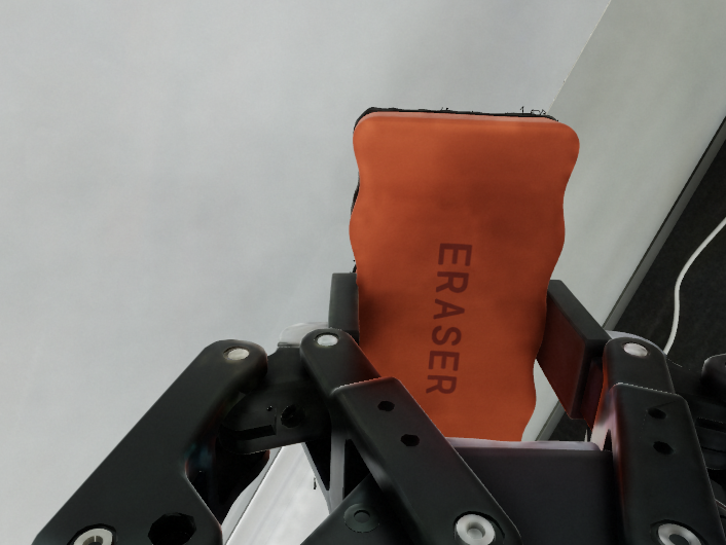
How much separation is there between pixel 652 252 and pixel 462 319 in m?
1.027

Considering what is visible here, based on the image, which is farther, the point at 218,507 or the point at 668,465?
the point at 218,507

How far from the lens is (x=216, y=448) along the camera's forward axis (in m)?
0.125

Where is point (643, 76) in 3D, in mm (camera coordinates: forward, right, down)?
(567, 274, -192)

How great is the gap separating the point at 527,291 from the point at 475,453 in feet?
0.221

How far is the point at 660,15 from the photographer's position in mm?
524

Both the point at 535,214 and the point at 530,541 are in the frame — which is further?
the point at 535,214

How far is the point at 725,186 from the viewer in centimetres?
108.3

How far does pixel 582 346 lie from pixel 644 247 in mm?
962

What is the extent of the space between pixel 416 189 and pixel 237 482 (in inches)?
3.14

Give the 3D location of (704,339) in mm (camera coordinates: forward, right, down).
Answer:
(1059, 604, 117)

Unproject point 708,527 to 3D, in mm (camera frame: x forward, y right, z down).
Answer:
(78, 44, 32)

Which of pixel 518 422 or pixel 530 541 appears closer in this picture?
pixel 530 541

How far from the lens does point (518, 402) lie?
17.0 cm

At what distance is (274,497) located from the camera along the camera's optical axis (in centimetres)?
32.1

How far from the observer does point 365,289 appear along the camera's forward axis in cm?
15.8

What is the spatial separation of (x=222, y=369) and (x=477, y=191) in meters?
0.077

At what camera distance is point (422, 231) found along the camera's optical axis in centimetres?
15.1

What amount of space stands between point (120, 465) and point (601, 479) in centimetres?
7.5

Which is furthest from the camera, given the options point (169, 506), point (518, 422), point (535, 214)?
point (518, 422)

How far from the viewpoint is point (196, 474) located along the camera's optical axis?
9.6cm

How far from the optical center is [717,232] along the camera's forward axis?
3.529ft

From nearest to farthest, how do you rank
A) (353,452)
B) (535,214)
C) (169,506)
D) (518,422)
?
(169,506) → (353,452) → (535,214) → (518,422)
